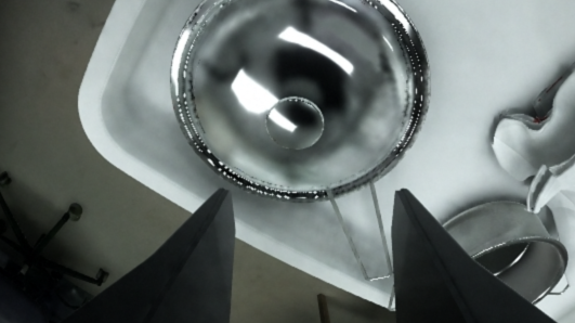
forward reach from the gripper tips to the spot at pixel 249,24: 5 centimeters
the spot at pixel 249,24 lateral offset from the gripper axis: 2 centimeters to the left
TCP to the spot at pixel 97,111 along tool axis: 6 centimeters
the spot at pixel 97,111 alignment move from the tool axis: 10 centimeters to the left, 1 centimeter up
